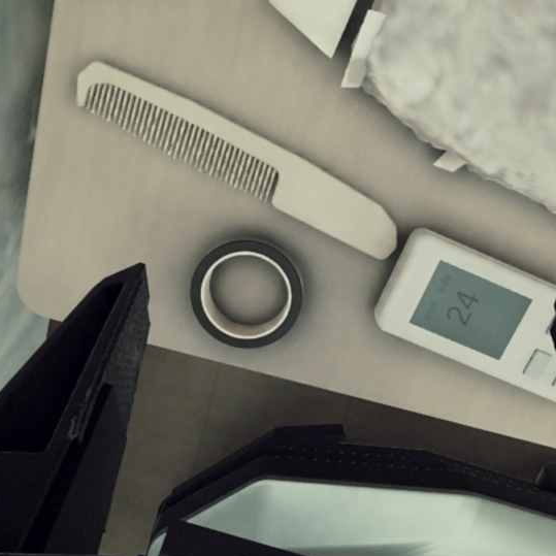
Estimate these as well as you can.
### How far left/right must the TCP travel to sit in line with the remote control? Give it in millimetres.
71 mm to the right

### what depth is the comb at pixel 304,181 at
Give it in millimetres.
282 mm

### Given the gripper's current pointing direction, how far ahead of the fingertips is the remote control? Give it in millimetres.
116 mm

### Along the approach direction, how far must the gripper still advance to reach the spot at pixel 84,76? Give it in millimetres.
173 mm

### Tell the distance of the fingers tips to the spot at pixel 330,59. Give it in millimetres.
181 mm

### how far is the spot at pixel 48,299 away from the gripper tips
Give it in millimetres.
227 mm

